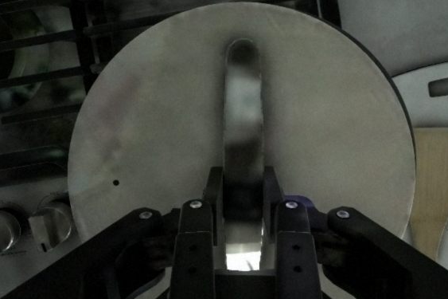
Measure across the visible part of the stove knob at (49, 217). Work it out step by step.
Physical size ≈ 4.3 cm
Edges: (45, 203), (58, 243)
Size in the image = √((58 − 45)² + (243 − 203)²) = 42 px
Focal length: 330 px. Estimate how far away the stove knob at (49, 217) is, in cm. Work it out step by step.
Distance = focal length × physical size / size in the image = 330 × 4.3 / 42 = 33.8 cm
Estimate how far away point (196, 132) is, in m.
0.19
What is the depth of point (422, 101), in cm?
35.2
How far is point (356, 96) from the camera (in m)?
0.19
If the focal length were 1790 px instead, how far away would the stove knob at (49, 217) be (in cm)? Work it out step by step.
Distance = focal length × physical size / size in the image = 1790 × 4.3 / 42 = 183.3 cm
